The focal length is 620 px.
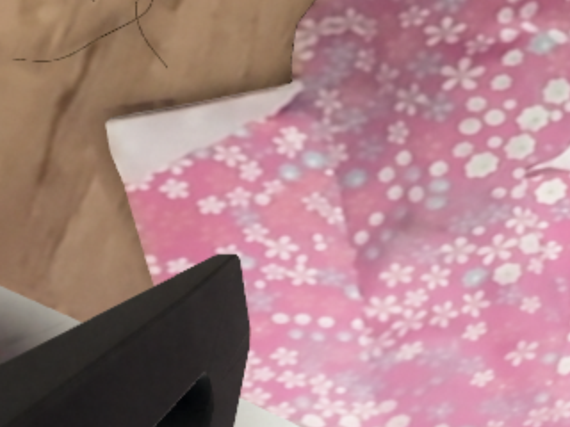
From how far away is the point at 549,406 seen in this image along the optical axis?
0.248m

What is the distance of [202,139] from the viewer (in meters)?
0.224

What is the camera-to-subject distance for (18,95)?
0.236 metres

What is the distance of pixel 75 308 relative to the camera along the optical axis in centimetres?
27.2

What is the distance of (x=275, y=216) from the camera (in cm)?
23.3

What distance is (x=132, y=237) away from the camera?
0.253 m

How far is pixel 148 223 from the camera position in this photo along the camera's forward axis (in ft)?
0.805

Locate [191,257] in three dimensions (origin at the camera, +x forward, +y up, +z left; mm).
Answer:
(248, -15, 32)

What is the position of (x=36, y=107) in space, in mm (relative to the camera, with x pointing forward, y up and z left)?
(237, 38, 83)

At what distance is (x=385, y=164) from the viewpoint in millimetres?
213

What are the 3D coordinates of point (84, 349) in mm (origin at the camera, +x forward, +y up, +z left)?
(54, -10, 14)

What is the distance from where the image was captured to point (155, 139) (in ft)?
0.746
